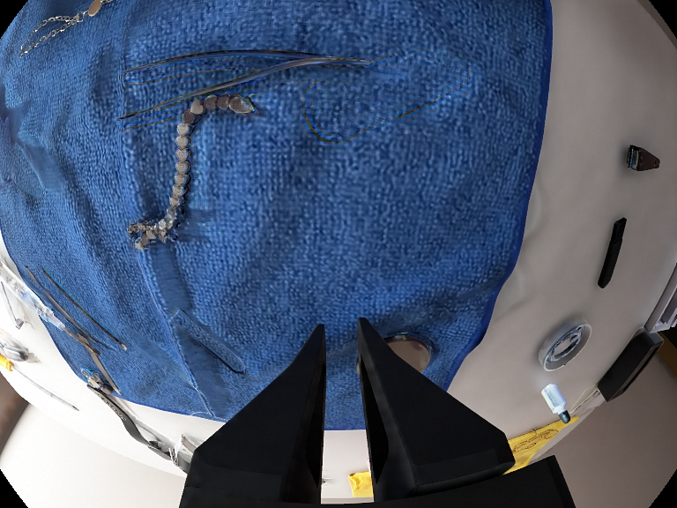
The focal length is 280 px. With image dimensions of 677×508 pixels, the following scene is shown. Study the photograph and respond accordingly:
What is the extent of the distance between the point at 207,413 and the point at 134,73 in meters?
0.221

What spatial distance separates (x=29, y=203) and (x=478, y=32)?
0.236 meters

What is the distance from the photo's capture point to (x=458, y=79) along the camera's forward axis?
7.7 centimetres

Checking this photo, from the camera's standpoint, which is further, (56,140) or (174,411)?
(174,411)

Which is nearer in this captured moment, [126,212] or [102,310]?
[126,212]

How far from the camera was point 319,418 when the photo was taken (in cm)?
8.6

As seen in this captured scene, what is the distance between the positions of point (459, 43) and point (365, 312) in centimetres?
11.8

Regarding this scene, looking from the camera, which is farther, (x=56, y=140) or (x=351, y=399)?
(x=351, y=399)

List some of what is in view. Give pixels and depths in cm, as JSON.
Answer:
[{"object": "black rectangular box", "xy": [624, 376], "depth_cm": 17.0}, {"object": "metal tweezers", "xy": [309, 56], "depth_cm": 7.0}, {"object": "heart bead bracelet", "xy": [183, 141], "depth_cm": 8.3}, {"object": "clear tester screwdriver", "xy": [31, 301], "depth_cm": 10.9}]

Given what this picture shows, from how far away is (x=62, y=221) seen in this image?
9.3 cm

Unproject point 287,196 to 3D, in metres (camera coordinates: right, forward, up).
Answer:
(-0.018, 0.097, 0.021)

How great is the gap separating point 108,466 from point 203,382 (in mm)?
543

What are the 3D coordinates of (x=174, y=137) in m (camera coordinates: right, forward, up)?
(-0.061, 0.084, 0.043)

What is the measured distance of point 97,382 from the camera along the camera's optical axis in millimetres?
160

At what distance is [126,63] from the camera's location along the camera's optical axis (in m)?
0.065

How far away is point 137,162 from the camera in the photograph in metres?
0.085

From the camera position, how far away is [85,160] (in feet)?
0.271

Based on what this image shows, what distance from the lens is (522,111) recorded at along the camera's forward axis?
0.270ft
